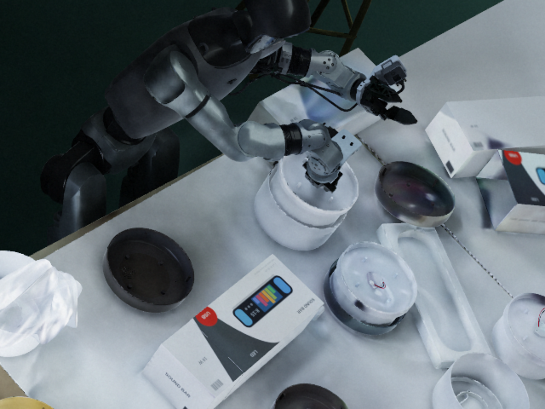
(1) need distance the dark brown disc seen at (168, 280) to the white printed carton seen at (258, 324)
Reply in plain English.
Solution: The segment joining the dark brown disc seen at (168, 280) and the white printed carton seen at (258, 324) has a length of 0.7ft.
(2) The spot at pixel (138, 284) is less than 7ft from camera, true? Yes or no?
Solution: no
(3) From where this photo was taken, how far away is the spot at pixel (177, 109)? Reply in plain English.
Solution: From where the picture was taken, the spot at pixel (177, 109) is about 10.5ft away.
(4) Of the two, the white printed carton seen at (258, 324) and the spot at pixel (380, 162), which is closest to the camera? Reply in plain English.
Solution: Between the white printed carton seen at (258, 324) and the spot at pixel (380, 162), the lens is nearest to the white printed carton seen at (258, 324).
